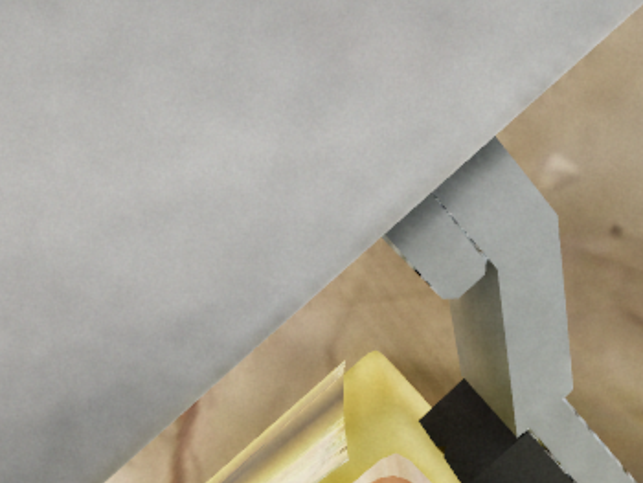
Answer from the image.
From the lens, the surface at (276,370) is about 20.3 cm away.
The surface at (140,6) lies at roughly 9.7 cm from the camera.
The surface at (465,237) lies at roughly 11.5 cm from the camera.
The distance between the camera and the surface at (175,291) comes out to 10.2 cm.
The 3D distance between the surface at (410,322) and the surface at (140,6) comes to 11.5 cm.
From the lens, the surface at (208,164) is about 10.1 cm away.
